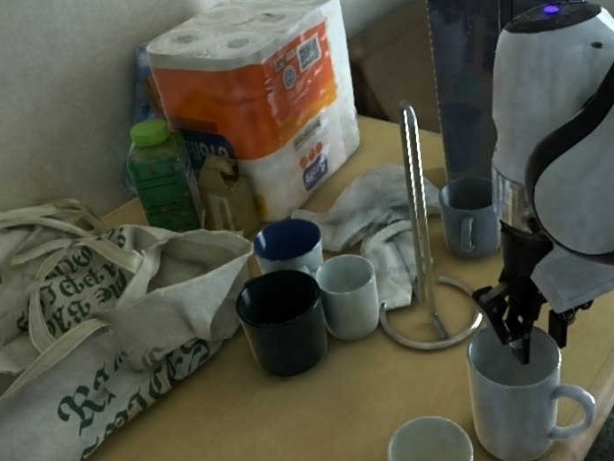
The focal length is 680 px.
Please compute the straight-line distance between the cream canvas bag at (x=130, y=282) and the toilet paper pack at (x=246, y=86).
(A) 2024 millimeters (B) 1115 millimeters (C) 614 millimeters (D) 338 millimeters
D
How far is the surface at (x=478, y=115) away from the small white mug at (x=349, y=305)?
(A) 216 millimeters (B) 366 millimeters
B
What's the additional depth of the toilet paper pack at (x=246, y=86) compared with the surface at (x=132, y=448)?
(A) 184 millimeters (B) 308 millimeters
A
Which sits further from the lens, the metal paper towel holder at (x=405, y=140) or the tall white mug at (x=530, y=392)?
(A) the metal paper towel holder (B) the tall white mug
A
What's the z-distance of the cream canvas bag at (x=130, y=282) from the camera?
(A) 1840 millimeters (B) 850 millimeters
B
